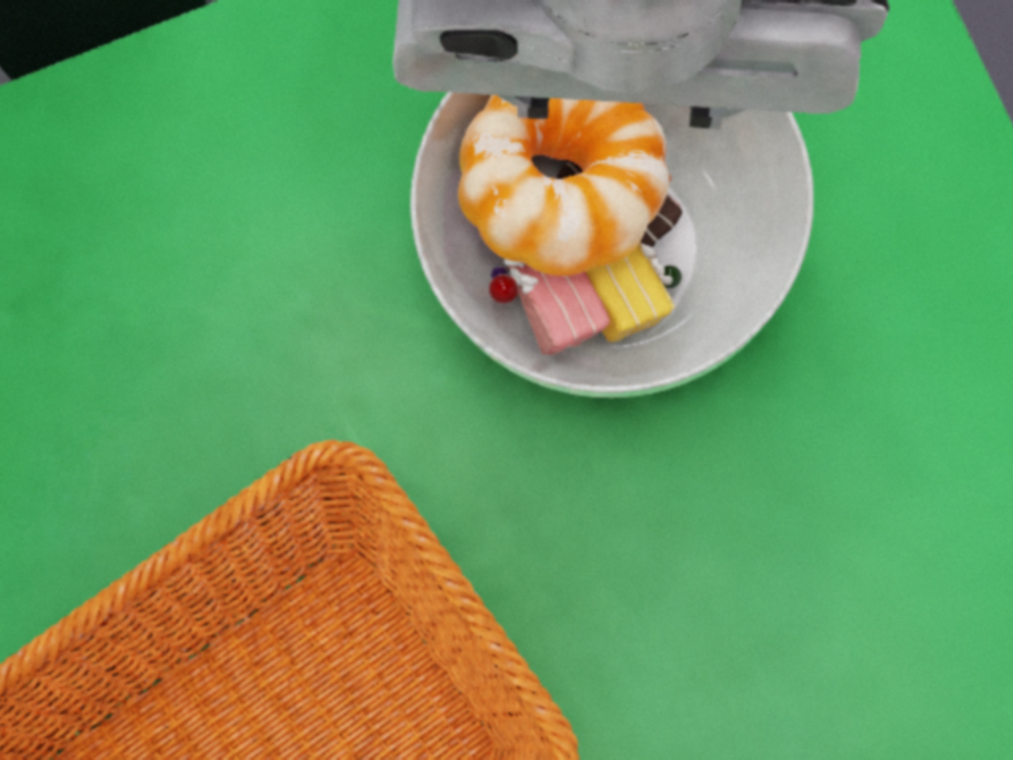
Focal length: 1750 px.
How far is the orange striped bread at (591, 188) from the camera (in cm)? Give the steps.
Actual span ≈ 10.7 cm
Edges: (459, 182), (667, 192)
Span in the image = √((667 − 459)² + (192 − 182)²) = 208 px
Distance = focal length × actual span ÷ span in the image = 1750 × 10.7 ÷ 208 = 90.0 cm
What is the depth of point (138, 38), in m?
1.016
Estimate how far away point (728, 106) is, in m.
0.767
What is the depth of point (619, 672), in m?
0.911
